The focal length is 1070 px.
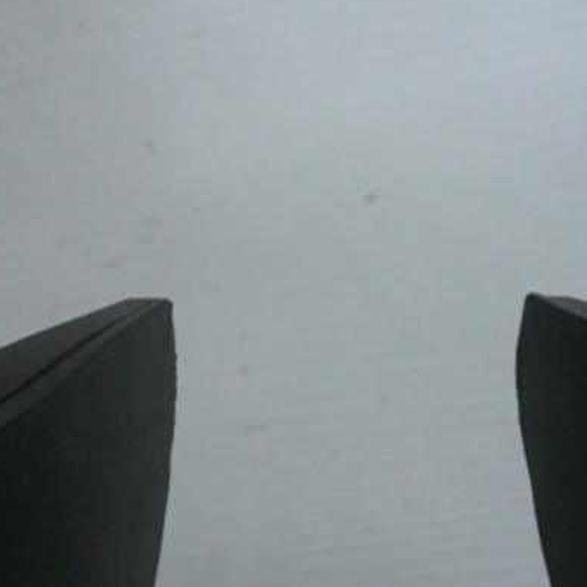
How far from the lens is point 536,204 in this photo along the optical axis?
0.893 feet

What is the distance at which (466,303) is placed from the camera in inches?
10.68

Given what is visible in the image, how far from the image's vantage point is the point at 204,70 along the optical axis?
27.3 cm

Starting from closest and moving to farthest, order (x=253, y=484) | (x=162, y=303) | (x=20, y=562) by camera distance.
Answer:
(x=20, y=562)
(x=162, y=303)
(x=253, y=484)

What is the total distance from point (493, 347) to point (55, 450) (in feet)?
0.708

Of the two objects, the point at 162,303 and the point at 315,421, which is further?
the point at 315,421

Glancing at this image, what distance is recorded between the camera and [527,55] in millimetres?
273

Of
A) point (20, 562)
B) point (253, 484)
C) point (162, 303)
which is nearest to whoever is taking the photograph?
point (20, 562)

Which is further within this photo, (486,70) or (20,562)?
(486,70)

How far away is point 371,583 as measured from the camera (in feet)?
0.883

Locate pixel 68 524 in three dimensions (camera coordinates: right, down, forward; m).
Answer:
(-0.014, 0.015, 0.069)

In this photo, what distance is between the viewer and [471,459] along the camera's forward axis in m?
0.270

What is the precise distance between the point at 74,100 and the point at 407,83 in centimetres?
8.6

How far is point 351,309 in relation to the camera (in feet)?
0.889

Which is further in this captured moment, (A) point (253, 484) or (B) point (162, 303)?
(A) point (253, 484)

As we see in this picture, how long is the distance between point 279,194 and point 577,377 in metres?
0.185

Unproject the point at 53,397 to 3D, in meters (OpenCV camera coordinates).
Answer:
(-0.014, 0.006, 0.065)

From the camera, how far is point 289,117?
0.894 feet

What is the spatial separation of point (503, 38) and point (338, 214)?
2.47 inches

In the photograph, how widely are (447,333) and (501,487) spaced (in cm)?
4.0

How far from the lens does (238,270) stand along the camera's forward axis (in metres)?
0.271

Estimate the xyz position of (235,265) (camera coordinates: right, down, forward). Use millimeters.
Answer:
(-15, -7, 271)

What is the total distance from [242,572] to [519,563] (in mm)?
68
